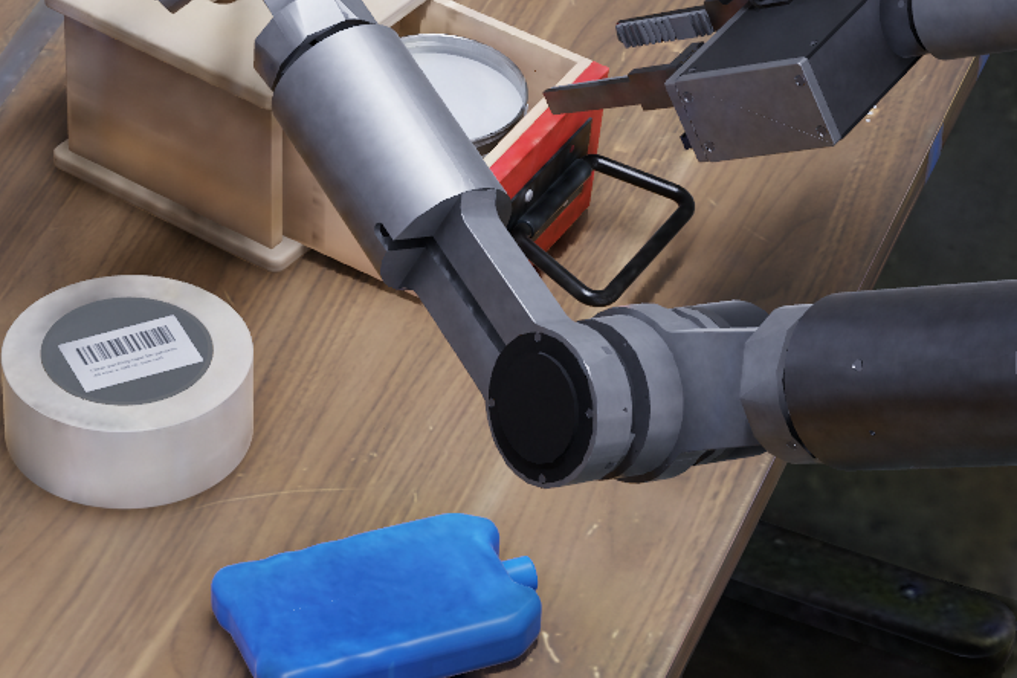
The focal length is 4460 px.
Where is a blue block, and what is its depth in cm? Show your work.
Location: (312, 622)
Edges: (237, 645), (535, 573)
Size in the image = √((535 - 237)² + (645 - 573)²) = 307 px
Physical size ≈ 14.3 cm
Depth = focal length · physical size / size in the image = 4460 · 14.3 / 307 = 207.7 cm
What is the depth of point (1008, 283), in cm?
157.7
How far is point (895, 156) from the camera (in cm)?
230.2
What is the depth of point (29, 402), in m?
2.07
